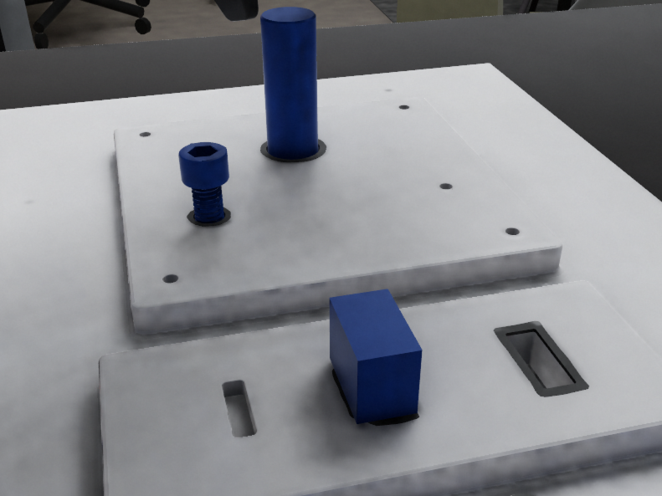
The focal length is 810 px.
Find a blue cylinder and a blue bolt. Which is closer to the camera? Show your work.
Blue cylinder: pixel (289, 91), depth ≈ 24.1 cm
Blue bolt: pixel (210, 168), depth ≈ 21.0 cm
Depths: 21.0 < 24.1
Closer: blue bolt
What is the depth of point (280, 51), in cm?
23.5
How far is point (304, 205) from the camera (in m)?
0.229
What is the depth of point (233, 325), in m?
0.197
